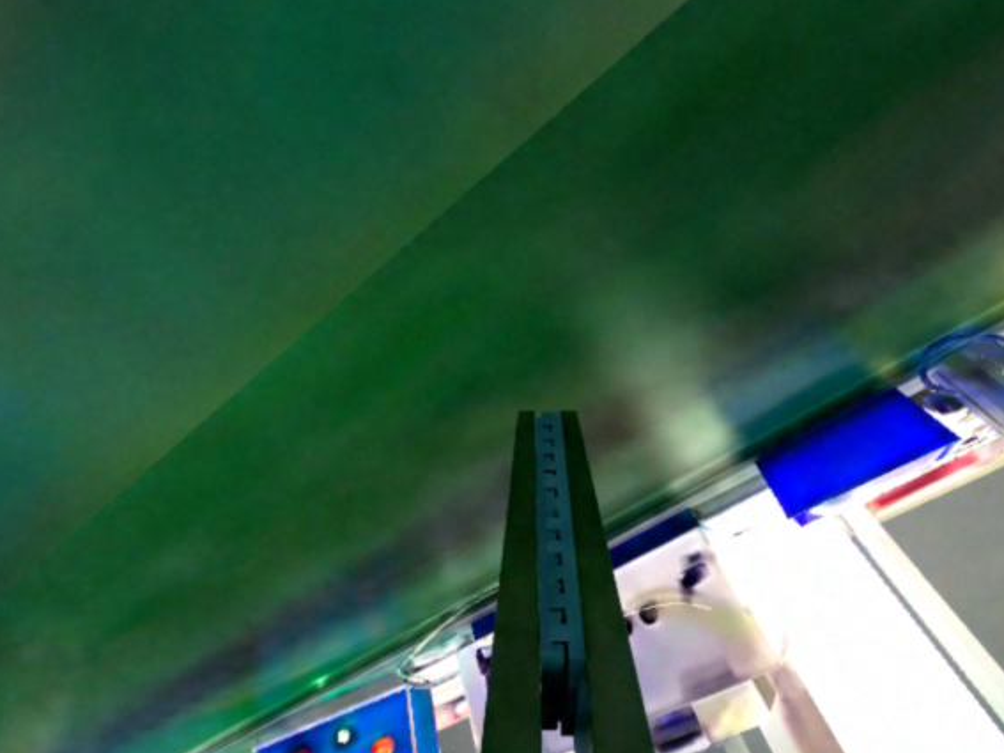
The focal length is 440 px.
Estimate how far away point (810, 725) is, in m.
0.483
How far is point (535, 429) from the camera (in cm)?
8.7
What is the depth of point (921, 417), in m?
0.393
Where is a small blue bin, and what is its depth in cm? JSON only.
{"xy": [868, 450], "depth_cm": 40.3}
